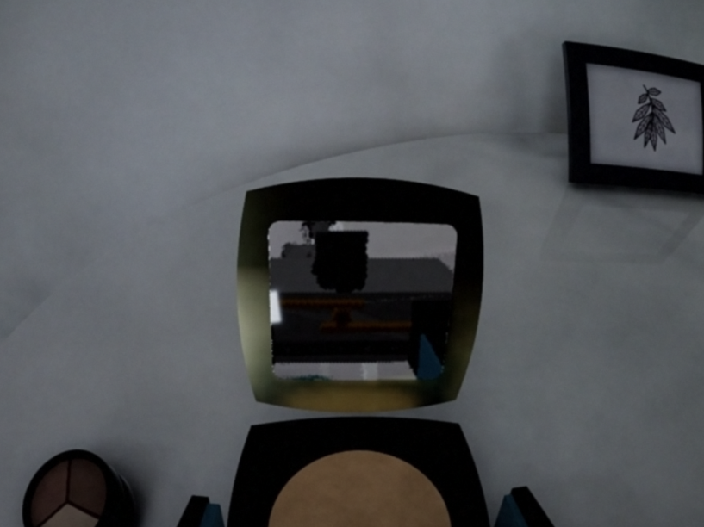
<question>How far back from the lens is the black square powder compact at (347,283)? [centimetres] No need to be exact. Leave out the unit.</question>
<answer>11</answer>
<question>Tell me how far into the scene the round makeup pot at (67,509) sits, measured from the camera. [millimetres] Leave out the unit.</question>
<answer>118</answer>
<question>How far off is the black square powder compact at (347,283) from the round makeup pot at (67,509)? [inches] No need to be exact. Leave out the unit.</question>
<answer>6</answer>
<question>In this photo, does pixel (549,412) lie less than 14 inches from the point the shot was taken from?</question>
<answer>yes</answer>
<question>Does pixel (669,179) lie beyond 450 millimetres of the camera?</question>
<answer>no</answer>
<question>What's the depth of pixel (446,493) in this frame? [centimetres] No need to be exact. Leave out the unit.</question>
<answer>10</answer>
